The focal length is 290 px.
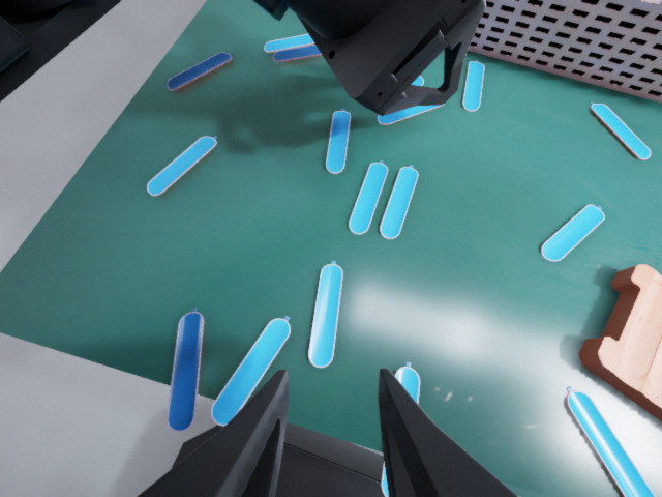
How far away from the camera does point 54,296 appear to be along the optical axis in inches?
7.30

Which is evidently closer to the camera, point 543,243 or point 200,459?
point 200,459

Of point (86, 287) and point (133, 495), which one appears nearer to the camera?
point (86, 287)

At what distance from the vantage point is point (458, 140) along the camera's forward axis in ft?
0.726

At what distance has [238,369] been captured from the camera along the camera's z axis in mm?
163

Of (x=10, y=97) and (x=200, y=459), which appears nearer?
(x=200, y=459)

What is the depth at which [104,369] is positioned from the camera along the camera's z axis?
850 mm

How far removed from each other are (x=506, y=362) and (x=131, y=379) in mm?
984

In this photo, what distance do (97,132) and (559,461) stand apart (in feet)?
5.122

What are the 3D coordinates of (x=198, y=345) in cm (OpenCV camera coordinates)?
(-7.5, 5.5, 16.9)

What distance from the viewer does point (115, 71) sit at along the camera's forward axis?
1.307 meters

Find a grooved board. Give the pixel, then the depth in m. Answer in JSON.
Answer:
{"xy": [635, 354], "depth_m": 0.148}

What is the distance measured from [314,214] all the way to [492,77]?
0.680 feet

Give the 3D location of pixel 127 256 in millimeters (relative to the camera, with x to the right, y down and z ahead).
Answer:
(-129, 5, 194)

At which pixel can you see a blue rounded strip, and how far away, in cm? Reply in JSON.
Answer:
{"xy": [186, 354], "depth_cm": 16.8}

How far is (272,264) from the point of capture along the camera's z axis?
18.8 cm

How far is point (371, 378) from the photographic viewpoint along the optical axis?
0.526 feet

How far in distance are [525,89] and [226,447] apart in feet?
1.046

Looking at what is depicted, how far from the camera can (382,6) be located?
12.2 centimetres
